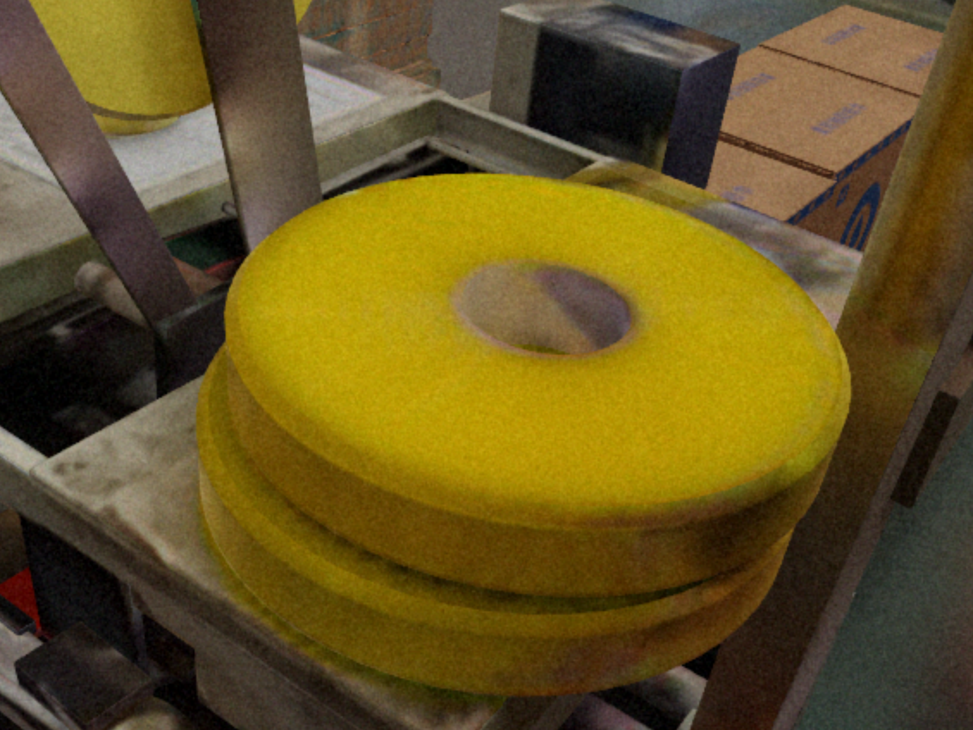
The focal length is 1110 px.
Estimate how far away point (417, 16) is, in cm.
168.1
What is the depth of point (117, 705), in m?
0.47
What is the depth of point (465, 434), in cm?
43.5
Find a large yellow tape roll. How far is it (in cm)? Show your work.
Position in the image: (340, 371)
Endpoints: (225, 334), (840, 437)
Size in the image = √((840 - 225)² + (437 - 334)²) = 624 px
Physical size ≈ 26.2 cm
Distance = focal length × physical size / size in the image = 1110 × 26.2 / 624 = 46.6 cm
